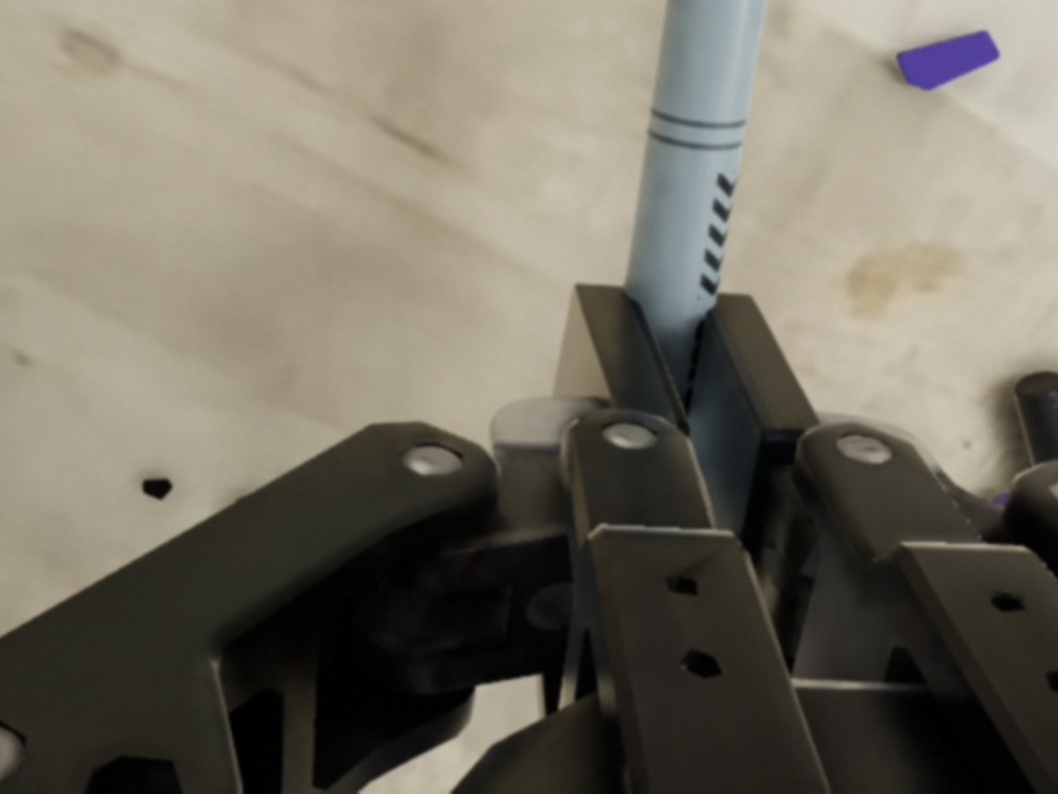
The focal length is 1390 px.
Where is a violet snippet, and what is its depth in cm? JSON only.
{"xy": [957, 57], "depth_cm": 19.6}
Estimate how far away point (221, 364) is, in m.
0.215
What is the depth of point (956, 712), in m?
0.094
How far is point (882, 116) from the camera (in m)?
0.202
